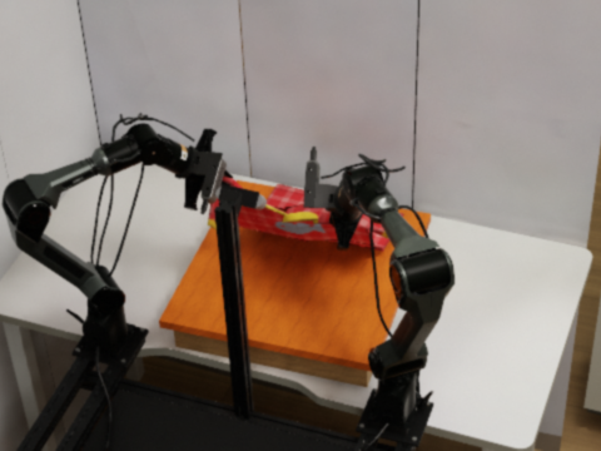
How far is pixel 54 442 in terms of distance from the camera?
3330mm

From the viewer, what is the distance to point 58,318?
115.13 inches

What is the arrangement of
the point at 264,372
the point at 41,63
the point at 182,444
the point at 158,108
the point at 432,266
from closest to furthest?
the point at 432,266 → the point at 182,444 → the point at 264,372 → the point at 41,63 → the point at 158,108

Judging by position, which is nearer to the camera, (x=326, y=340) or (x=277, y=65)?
(x=326, y=340)

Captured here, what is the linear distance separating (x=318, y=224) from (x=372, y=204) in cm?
43.5

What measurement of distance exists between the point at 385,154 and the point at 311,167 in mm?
549

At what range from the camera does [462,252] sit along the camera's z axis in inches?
119.76

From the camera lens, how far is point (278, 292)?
2829mm

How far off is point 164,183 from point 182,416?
773 mm

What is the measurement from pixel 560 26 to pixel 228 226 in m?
0.86

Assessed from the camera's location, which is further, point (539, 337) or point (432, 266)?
point (539, 337)

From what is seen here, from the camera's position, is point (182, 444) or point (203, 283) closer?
point (182, 444)

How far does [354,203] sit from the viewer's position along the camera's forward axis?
2.50 metres

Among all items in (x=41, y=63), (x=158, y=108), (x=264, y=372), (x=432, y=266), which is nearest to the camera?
(x=432, y=266)

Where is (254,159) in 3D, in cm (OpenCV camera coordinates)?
(-10.9, -15.7, 324.2)

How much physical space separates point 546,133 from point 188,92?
83.6 cm

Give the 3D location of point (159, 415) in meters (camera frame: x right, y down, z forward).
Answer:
(-0.279, 0.375, 2.671)

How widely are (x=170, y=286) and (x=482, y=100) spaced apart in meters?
0.79

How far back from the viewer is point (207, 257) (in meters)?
2.92

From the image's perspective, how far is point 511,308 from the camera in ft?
9.52

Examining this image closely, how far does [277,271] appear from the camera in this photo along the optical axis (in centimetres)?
287.9

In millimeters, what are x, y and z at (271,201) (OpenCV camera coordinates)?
(-66, -55, 3050)

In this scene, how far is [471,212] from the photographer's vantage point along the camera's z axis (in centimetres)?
312.1
